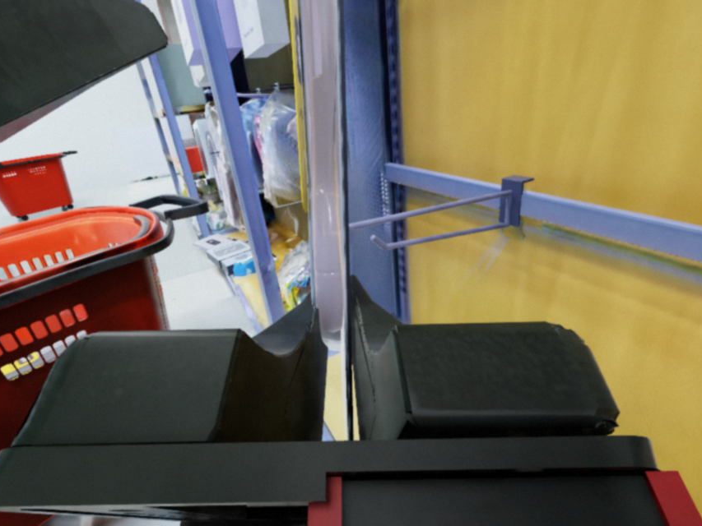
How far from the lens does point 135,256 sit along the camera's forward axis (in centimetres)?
43.7

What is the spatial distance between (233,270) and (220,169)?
1.276ft

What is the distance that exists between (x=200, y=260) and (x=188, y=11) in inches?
37.34

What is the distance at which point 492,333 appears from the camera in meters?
0.036

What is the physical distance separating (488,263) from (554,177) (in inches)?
6.43

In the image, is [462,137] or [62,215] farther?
[62,215]

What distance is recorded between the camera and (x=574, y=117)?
1.211 ft

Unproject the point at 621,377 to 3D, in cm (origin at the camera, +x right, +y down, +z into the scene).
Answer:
(30.5, 13.0, 40.4)

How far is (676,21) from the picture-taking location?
0.283 meters

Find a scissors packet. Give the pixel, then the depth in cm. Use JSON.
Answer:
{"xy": [325, 40], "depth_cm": 9.1}

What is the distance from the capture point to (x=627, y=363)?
39.4 centimetres

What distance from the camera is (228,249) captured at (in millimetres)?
1253

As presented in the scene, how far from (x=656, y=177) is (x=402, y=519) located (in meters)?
0.411

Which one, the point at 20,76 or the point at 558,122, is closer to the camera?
the point at 20,76

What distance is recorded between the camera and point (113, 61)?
0.116 m

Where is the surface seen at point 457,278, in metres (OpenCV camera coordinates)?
(0.181, 0.027, 0.608)

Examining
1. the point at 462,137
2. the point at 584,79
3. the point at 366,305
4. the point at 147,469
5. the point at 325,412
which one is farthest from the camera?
the point at 325,412

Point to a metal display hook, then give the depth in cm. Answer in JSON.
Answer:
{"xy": [512, 188], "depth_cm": 41.4}

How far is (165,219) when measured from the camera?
58.5 centimetres
